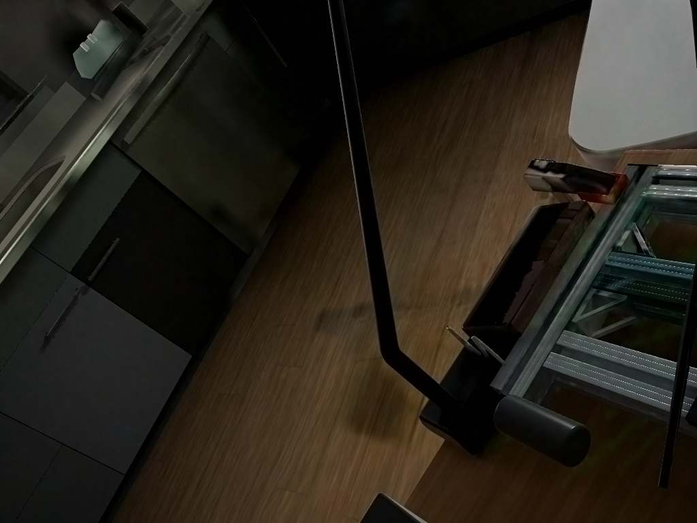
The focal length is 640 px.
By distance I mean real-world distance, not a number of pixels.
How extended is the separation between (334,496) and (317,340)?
1.978ft

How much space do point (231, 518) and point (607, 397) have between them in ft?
5.415

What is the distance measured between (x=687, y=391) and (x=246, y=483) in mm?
1715

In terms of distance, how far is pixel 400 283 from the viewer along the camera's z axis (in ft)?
6.833

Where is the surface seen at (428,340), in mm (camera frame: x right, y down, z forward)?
(229, 227, 1837)

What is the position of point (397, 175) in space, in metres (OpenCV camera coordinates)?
(0.193, -0.336, 2.512)

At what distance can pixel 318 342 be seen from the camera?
7.160 ft

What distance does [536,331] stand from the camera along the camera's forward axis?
0.575 m

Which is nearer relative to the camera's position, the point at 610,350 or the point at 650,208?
the point at 610,350

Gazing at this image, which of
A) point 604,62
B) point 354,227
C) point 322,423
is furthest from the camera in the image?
point 354,227

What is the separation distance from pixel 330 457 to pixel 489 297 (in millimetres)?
1316

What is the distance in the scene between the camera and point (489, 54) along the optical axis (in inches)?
103.11

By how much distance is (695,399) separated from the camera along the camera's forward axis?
437 mm

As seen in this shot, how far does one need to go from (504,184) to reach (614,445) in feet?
5.272

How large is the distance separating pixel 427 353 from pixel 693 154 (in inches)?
48.21

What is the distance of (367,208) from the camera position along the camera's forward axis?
58.6 centimetres

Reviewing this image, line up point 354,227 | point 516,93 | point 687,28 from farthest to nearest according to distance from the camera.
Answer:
point 354,227 > point 516,93 > point 687,28

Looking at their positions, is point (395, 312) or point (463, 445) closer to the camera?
point (463, 445)

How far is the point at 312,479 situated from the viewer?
71.02 inches

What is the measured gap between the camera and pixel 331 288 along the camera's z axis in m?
2.332

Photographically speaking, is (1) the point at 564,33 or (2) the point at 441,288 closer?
(2) the point at 441,288

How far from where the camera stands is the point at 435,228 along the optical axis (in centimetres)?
213.9

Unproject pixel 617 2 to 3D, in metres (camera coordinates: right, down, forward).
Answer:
(0.379, -0.365, 0.905)
